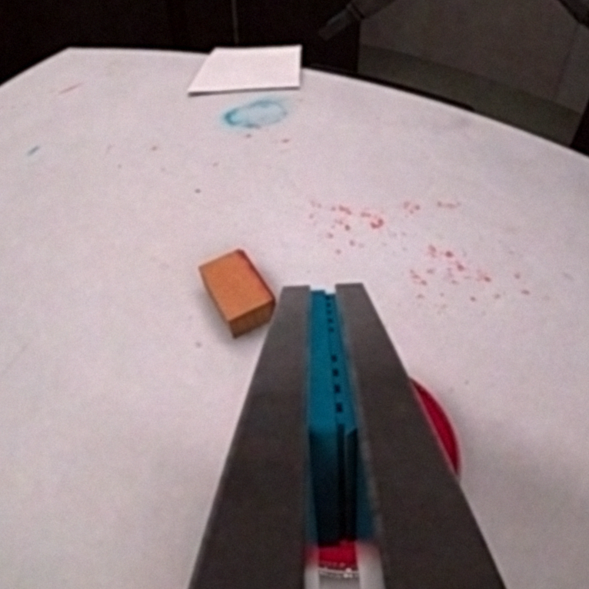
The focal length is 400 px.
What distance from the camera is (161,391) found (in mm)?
160

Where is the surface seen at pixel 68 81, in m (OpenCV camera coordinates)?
(-0.294, -0.270, 0.412)

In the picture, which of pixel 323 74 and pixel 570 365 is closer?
pixel 570 365

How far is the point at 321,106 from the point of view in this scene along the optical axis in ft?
1.00

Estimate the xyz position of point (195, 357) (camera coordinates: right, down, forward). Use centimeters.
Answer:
(-4.3, 2.7, 17.0)

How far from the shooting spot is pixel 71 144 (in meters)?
0.30

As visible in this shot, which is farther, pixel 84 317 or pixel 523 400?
pixel 84 317

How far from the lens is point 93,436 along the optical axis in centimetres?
14.7

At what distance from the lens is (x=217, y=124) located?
0.963 ft

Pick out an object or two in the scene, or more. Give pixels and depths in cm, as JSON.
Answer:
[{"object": "wooden block stamp", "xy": [226, 277], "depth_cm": 17.6}]

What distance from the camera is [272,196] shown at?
0.23 metres

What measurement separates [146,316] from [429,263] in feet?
0.47

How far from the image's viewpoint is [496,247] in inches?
7.92

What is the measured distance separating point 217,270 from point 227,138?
145 mm

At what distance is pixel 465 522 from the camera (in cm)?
2.4

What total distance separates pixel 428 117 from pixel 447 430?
0.856ft

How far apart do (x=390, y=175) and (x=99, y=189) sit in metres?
0.20

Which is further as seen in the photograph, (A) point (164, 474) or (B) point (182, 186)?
(B) point (182, 186)
